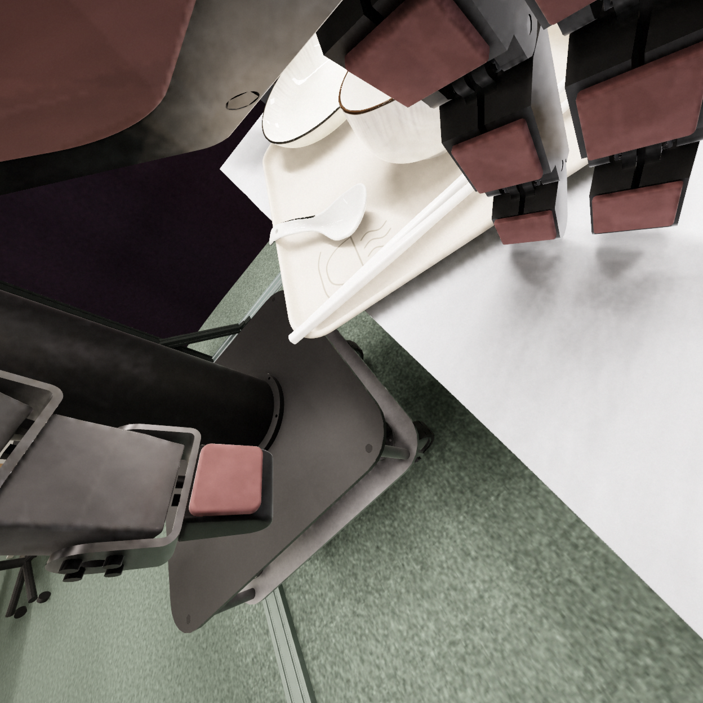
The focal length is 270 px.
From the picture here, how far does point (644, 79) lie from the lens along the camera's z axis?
0.067 metres

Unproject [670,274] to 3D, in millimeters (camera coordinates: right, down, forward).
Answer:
(133, -32, 114)

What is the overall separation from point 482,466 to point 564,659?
0.340m

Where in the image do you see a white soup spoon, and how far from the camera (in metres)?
[347, 209], 0.239 metres

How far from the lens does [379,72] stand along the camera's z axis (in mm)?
66

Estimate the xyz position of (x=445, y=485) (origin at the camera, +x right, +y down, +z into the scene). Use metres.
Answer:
(0.247, 0.349, 0.704)

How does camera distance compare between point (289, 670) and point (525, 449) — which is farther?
point (289, 670)

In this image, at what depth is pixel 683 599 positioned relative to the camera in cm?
8.3

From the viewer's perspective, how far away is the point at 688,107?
0.236 feet

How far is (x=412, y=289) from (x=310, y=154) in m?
0.278

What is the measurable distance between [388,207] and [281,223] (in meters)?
0.112

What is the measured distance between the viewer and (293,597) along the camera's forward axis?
2.689 feet

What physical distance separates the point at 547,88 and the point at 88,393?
0.471 metres

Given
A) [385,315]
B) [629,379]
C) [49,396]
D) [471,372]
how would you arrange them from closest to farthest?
[49,396] → [629,379] → [471,372] → [385,315]

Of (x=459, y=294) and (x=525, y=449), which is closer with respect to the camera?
(x=525, y=449)

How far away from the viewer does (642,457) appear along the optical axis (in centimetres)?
9.9

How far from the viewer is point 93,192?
1217mm

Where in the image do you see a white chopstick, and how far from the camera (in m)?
(307, 326), 0.197 m

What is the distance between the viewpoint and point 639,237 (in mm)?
125
